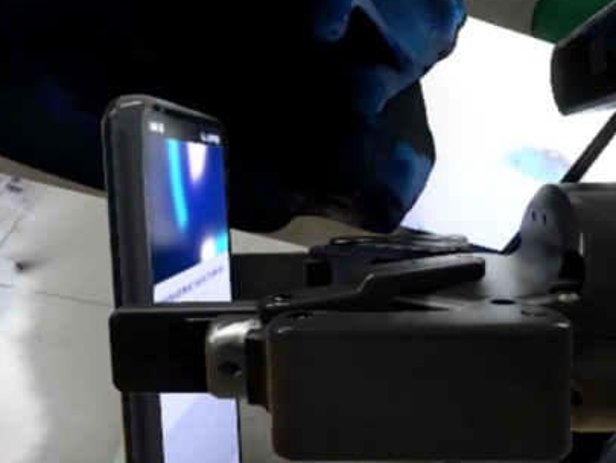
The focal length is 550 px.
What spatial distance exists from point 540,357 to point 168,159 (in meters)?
0.110

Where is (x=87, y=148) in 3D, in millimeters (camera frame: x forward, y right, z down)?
(307, -119, -45)

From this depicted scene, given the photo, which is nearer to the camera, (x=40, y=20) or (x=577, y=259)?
(x=577, y=259)

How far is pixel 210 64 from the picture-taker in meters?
0.280

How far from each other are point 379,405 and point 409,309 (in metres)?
0.044

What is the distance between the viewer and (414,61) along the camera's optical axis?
0.268 metres

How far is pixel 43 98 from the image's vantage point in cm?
31.5

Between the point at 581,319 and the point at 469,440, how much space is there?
49 millimetres

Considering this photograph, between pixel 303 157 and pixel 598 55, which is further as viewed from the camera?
pixel 303 157

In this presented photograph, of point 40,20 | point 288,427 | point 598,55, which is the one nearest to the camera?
point 288,427

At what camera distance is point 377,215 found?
1.031ft

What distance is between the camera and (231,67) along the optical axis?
0.279 meters

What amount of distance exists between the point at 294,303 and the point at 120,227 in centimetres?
4.9

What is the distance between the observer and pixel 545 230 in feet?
0.518

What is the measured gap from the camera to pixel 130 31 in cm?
28.3

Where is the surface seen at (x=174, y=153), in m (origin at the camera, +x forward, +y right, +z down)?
(0.162, -0.039, -0.023)

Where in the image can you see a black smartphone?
(189, 197)

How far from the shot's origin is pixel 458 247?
176 millimetres
